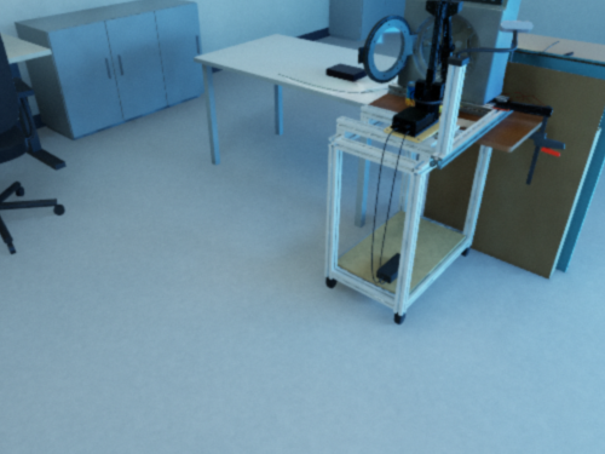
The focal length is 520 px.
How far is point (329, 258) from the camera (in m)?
2.164
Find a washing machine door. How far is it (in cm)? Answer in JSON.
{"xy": [386, 41], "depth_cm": 197.0}
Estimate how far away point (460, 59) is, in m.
1.467
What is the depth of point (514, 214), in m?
2.285
